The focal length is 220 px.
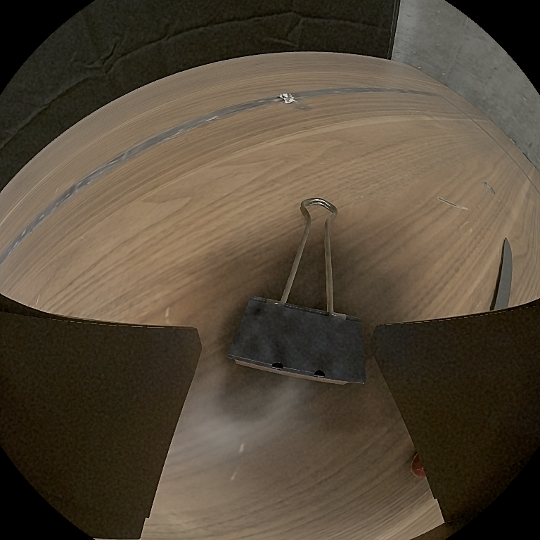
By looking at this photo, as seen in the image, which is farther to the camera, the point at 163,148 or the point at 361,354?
the point at 163,148

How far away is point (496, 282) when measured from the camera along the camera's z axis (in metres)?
0.109

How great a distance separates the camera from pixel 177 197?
135 millimetres

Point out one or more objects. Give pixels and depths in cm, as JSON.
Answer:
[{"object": "knife", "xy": [503, 284], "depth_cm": 10.3}, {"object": "binder clip", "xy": [317, 354], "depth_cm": 7.5}]

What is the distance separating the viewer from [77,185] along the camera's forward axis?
0.497ft

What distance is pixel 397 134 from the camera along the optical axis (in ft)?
0.568

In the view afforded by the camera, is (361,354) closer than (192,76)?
Yes

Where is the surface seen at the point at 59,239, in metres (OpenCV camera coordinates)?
(-0.178, -0.026, 0.126)

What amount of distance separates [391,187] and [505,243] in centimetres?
13.5

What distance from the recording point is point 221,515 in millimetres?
60

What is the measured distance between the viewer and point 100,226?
0.129m

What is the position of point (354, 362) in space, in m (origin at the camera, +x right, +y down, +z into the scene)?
(0.031, 0.034, 0.073)

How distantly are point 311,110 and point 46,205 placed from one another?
30.3cm

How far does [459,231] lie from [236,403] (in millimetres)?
189

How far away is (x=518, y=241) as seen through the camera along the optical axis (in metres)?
0.125

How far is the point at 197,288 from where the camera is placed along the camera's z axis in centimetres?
11.0

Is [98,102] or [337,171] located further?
[98,102]

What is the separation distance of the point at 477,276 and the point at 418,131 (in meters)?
0.184
